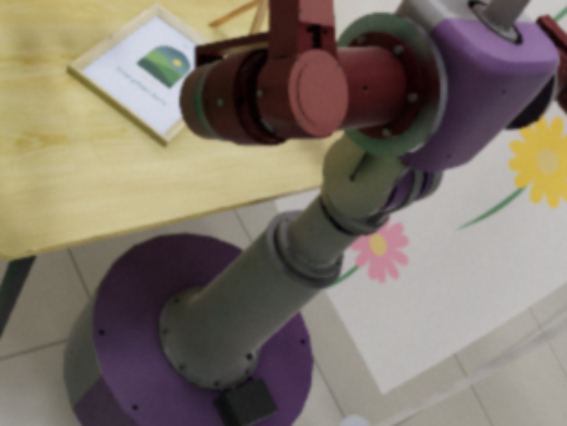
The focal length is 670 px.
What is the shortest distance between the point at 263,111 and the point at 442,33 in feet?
0.934

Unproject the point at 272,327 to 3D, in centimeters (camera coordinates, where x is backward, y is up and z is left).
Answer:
(-129.4, -22.1, 1.8)

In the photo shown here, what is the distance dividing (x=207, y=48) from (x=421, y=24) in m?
0.267

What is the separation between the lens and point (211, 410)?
1406mm

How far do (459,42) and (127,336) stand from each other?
0.959 m

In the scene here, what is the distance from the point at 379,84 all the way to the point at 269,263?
521 mm

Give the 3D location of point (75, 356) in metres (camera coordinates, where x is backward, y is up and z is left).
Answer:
(-1.451, -0.331, 0.467)

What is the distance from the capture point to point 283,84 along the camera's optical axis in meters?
0.584

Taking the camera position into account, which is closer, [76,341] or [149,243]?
[76,341]

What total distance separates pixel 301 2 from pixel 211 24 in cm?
88.3

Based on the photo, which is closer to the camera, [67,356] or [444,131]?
[444,131]

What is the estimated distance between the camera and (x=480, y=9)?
2.797 feet

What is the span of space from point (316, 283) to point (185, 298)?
0.427m

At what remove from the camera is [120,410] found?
1.311 metres

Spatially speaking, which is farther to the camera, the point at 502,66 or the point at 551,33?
the point at 551,33

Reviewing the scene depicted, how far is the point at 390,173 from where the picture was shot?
0.941m

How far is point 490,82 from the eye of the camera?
0.780 m

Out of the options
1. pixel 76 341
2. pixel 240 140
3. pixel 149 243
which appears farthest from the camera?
pixel 149 243

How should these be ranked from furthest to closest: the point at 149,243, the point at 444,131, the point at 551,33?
the point at 149,243 > the point at 551,33 > the point at 444,131

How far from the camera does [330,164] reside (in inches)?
40.27

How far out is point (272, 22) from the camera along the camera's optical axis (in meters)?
0.610

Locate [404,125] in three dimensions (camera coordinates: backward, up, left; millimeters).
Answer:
(-782, 101, -145)

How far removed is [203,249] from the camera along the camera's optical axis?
5.359ft
